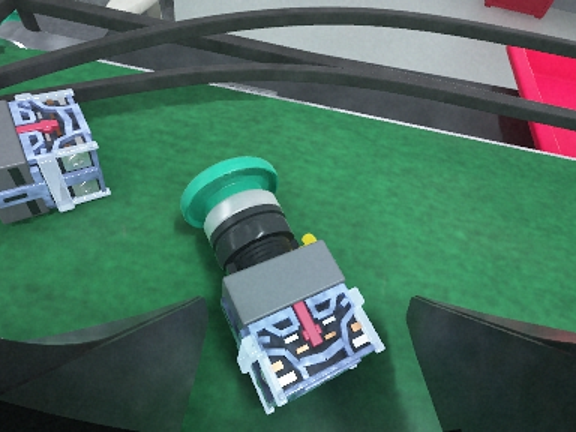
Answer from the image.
Q: Which is closer to where the photo was taken from, point (54,89) or point (248,258)?
A: point (248,258)
B: point (54,89)
A: A
Q: How far from the camera would you say point (333,72) is?
A: 8 centimetres
B: 13 centimetres
C: 20 centimetres
D: 32 centimetres
A: C
Q: Measured from the camera, is point (194,186) farther than point (152,125)?
A: No
B: Yes
A: A
Q: Say the depth of point (77,6).
A: 21 centimetres
B: 12 centimetres
A: A
Q: What's the depth of point (504,153) in this frame?
A: 34 centimetres
B: 82 centimetres
C: 53 centimetres
D: 22 centimetres
A: D
Q: How far would I have to move to get from point (152,125) to point (504,153) in a straight line?
A: 40 centimetres
B: 83 centimetres
C: 19 centimetres
D: 9 centimetres
A: C
